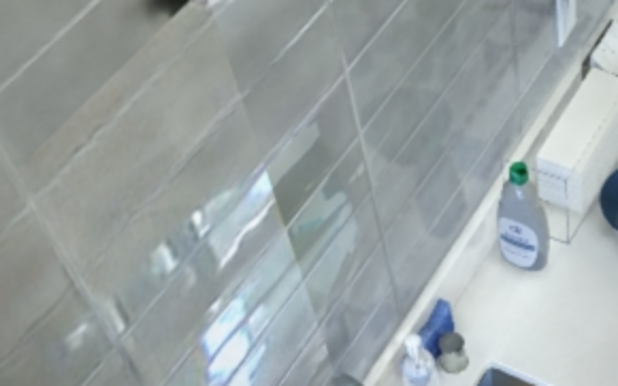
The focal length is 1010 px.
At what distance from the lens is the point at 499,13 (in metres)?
1.47

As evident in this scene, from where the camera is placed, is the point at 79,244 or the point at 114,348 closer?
the point at 79,244

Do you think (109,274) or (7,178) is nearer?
(7,178)

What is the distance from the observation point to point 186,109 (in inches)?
36.76

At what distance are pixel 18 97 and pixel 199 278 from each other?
33.4 centimetres

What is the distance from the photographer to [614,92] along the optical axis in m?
1.73

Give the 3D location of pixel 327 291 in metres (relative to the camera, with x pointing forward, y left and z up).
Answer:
(1.285, -0.023, -0.124)

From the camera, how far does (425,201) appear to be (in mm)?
1453

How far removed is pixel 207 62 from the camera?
937 mm

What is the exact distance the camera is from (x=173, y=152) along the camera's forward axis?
0.94 meters

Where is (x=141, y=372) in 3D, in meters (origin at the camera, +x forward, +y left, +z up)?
(1.009, 0.164, -0.176)

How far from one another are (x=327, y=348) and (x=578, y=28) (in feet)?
2.67

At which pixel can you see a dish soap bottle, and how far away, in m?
(514, 242), 1.621 m

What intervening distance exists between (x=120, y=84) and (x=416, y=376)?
747 millimetres

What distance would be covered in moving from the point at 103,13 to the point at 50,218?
0.563ft

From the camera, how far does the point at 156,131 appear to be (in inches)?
35.77

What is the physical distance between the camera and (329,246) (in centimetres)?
125.1

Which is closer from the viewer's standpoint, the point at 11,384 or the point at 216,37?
the point at 11,384
